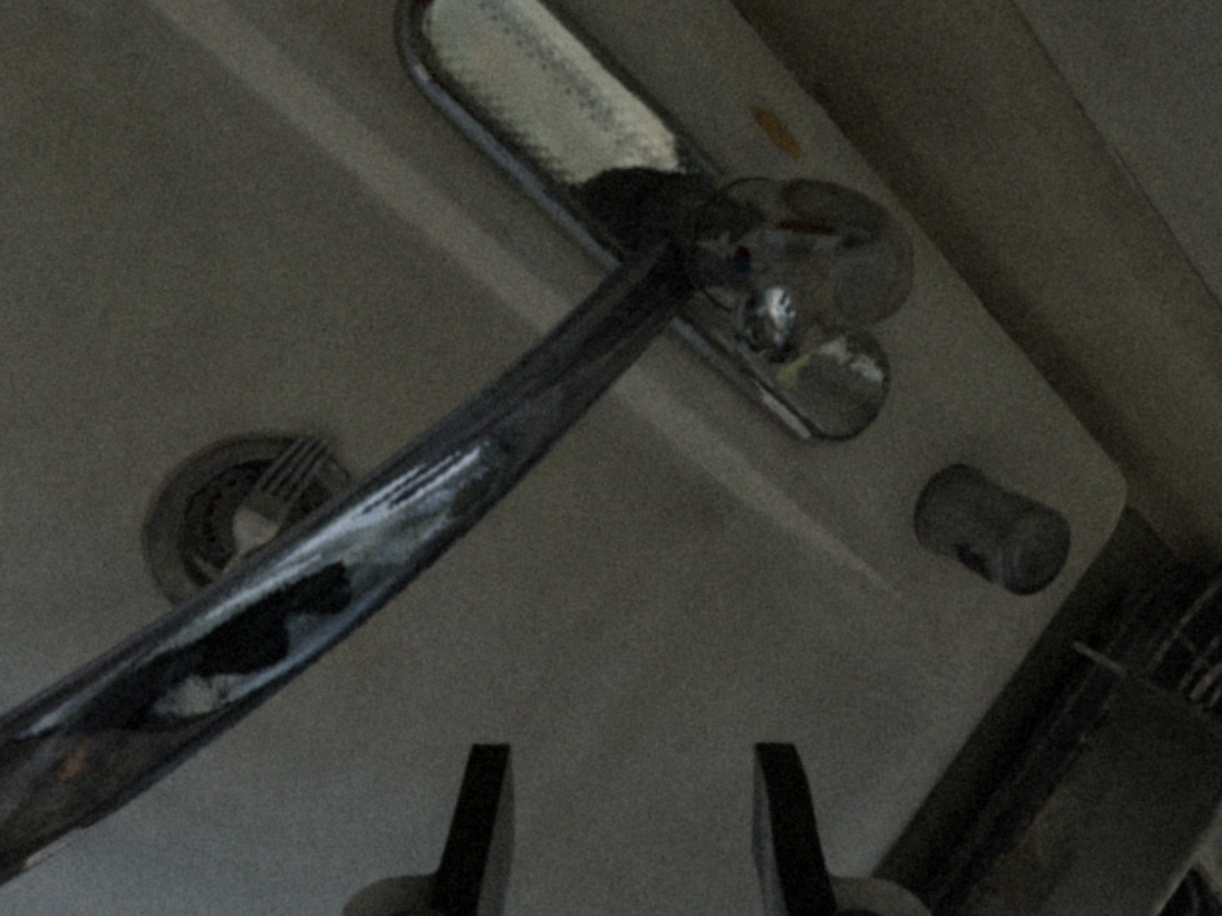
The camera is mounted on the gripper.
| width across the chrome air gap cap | 4.1 cm |
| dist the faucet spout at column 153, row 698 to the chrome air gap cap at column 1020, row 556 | 33.5 cm |
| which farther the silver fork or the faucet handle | the silver fork |
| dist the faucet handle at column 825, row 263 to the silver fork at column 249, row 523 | 43.2 cm |
